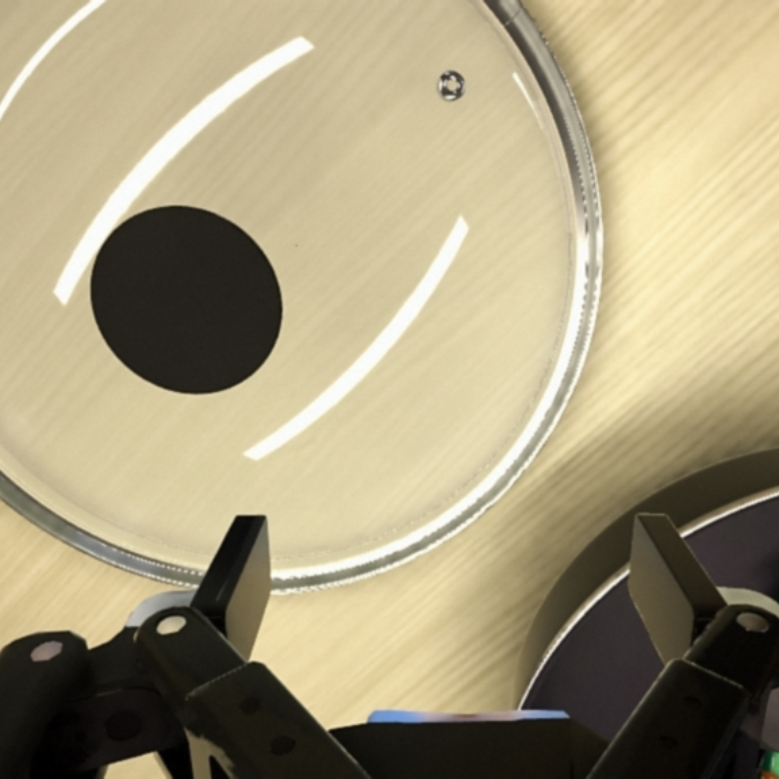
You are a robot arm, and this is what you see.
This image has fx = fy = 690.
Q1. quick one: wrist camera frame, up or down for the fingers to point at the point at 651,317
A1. Up

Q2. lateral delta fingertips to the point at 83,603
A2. Left 164 mm

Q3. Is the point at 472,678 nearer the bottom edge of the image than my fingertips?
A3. Yes

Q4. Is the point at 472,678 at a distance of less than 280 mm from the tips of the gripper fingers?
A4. Yes

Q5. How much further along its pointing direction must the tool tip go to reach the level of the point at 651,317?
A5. About 116 mm

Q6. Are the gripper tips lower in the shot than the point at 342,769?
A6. No

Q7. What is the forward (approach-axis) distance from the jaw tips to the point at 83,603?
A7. About 116 mm

